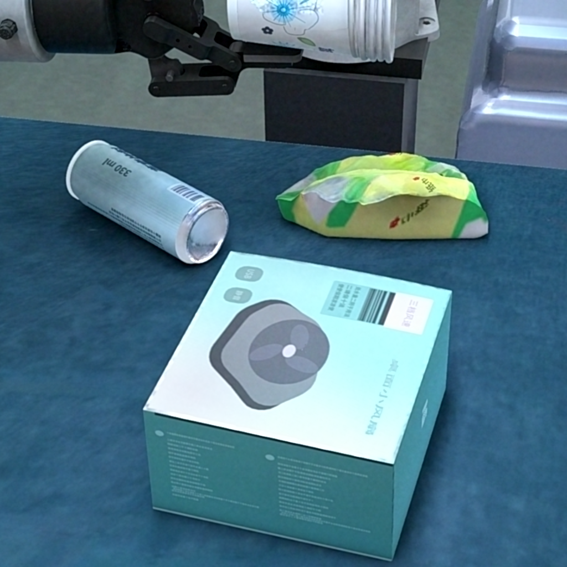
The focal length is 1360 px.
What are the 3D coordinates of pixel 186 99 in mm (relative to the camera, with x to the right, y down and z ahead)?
(-194, -370, 2735)

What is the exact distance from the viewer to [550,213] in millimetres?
1144

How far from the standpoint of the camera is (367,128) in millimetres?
1357

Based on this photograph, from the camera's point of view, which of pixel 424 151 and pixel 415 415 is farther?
pixel 424 151

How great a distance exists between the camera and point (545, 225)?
113.0 cm

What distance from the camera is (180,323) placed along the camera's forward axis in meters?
1.040

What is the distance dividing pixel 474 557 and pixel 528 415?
5.42 inches

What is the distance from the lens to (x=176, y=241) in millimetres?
1066

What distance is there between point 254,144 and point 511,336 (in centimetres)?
33.3

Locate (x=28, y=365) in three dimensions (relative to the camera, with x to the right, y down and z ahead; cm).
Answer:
(-18.9, 6.0, 100.6)

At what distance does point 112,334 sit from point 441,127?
5.579 ft

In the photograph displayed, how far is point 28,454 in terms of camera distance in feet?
3.066

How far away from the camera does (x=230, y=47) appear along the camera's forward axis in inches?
35.56

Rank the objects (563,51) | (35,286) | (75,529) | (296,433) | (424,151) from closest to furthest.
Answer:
1. (296,433)
2. (75,529)
3. (35,286)
4. (563,51)
5. (424,151)

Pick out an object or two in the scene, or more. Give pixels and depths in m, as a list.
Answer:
- light blue drink can (115,183): 1.103 m
- teal green product box (323,386): 0.848 m
- paper cup (252,22): 0.857 m

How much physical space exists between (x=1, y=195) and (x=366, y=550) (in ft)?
1.640

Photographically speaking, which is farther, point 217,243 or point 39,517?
point 217,243

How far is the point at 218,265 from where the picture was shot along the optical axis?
1095mm
